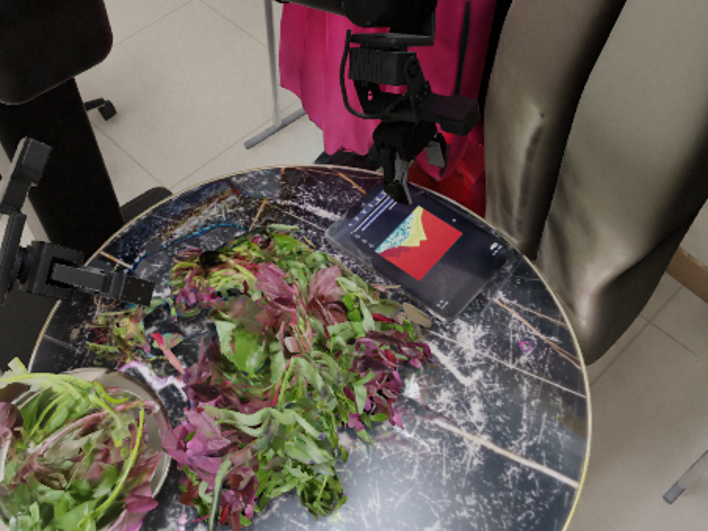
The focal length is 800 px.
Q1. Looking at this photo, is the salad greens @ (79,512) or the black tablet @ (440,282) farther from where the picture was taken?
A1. black tablet

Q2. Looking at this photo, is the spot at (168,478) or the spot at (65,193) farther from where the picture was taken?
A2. spot at (65,193)

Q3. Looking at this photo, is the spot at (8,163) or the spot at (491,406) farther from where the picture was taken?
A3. spot at (8,163)

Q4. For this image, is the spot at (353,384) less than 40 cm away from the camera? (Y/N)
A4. N

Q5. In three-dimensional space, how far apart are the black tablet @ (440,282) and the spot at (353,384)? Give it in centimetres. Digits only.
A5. 23.3

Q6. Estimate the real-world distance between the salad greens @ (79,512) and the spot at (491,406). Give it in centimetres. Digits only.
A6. 54.7

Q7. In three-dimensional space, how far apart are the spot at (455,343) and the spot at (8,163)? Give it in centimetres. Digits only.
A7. 79.0

